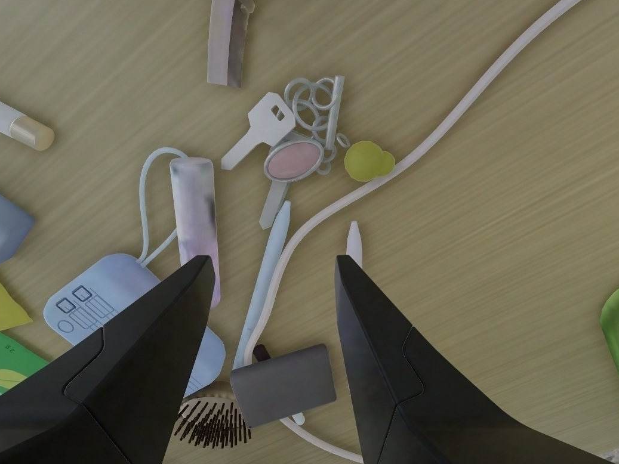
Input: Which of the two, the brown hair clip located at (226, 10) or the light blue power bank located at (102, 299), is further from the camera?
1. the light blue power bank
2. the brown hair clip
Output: 1. the light blue power bank
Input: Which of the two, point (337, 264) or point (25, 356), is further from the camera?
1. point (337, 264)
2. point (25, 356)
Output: 2. point (25, 356)
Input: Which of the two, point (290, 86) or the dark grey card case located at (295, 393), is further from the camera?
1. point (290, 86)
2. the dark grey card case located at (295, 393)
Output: 2. the dark grey card case located at (295, 393)
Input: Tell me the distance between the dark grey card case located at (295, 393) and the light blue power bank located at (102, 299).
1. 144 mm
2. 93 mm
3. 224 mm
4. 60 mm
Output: 1. 144 mm
